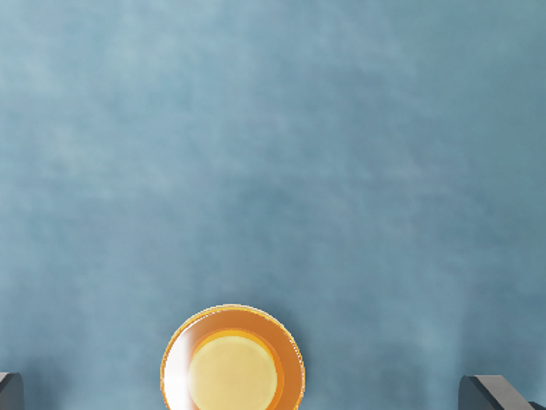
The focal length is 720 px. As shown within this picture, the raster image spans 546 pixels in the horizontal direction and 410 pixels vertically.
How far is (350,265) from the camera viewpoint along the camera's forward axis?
151 millimetres

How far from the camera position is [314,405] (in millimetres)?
153

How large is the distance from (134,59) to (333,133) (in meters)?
0.044

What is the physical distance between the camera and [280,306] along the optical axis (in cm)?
15.1

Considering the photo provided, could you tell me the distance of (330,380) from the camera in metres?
0.153

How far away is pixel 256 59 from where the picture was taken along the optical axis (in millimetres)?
147

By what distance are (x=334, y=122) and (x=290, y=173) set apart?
1.4cm

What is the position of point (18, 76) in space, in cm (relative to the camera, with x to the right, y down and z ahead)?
(-5.2, -2.7, 14.4)

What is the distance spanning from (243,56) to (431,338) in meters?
0.070

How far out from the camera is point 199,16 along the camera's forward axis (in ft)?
0.477

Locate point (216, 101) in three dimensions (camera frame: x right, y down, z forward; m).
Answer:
(-0.012, -0.021, 0.147)

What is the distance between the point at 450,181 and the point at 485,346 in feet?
0.115

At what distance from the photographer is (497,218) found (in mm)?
152

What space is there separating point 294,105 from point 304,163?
0.040ft

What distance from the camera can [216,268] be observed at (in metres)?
0.150

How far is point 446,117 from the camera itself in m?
0.150

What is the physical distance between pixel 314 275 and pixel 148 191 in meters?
0.039

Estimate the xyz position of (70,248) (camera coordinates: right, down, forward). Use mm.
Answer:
(-42, 9, 148)
